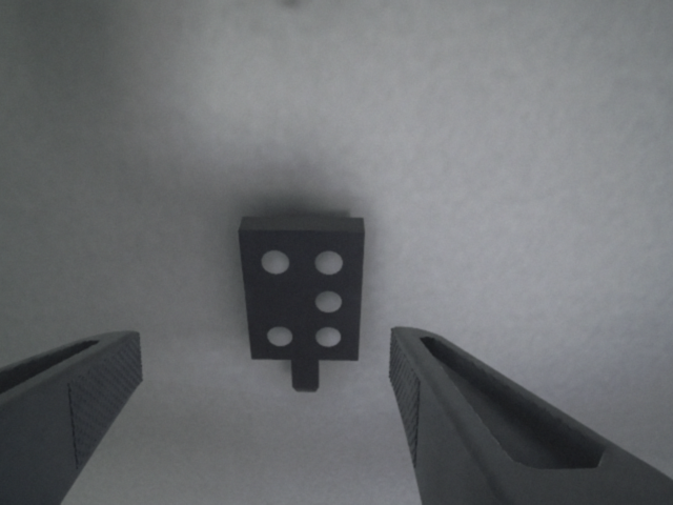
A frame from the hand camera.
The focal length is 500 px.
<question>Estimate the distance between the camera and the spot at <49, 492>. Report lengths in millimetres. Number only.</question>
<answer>63</answer>
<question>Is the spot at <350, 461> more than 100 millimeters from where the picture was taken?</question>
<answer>yes</answer>
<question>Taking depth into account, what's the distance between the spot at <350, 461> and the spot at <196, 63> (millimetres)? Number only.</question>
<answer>147</answer>
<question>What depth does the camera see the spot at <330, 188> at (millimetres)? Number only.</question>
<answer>127</answer>
